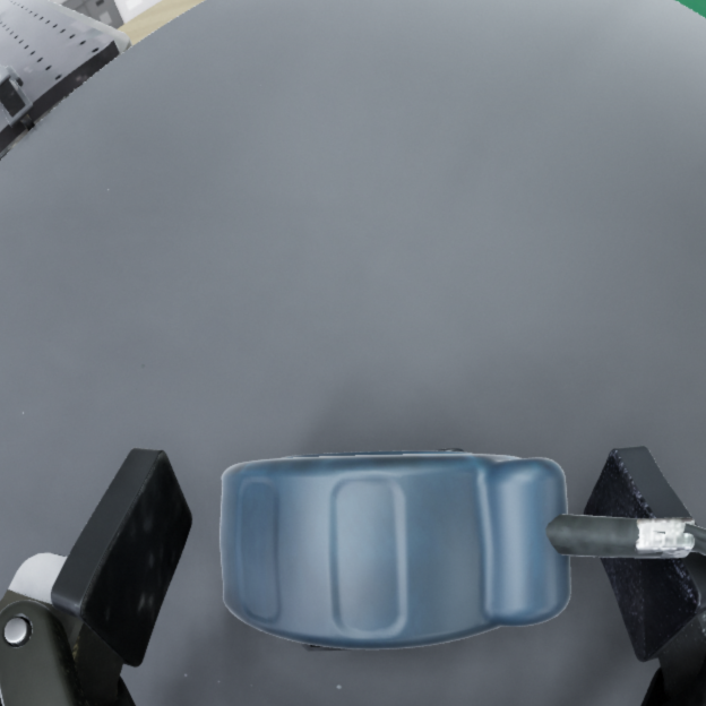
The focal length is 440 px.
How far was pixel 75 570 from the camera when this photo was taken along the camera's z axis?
51 millimetres

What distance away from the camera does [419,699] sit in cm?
9.3

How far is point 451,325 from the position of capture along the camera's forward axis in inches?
5.00

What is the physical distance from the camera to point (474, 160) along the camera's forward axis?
148 mm

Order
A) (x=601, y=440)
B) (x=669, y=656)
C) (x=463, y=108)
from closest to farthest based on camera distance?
(x=669, y=656) → (x=601, y=440) → (x=463, y=108)

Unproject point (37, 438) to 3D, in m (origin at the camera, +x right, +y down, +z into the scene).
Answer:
(-0.111, 0.030, 0.124)

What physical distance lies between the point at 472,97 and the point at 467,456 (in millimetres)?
163

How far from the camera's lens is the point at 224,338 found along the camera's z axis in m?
0.131

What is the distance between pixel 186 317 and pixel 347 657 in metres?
0.113

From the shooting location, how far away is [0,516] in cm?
11.6

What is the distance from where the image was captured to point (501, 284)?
0.428ft

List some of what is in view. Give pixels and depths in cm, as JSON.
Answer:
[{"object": "blue measuring tape", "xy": [454, 551], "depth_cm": 5.2}]

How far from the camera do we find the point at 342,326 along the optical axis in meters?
0.129

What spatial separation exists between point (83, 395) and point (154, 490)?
0.079 metres

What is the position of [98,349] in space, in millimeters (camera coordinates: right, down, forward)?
(-87, -1, 133)

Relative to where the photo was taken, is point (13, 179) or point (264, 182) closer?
point (264, 182)

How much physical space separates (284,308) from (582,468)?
10.1 centimetres

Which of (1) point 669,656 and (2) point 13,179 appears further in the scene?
(2) point 13,179
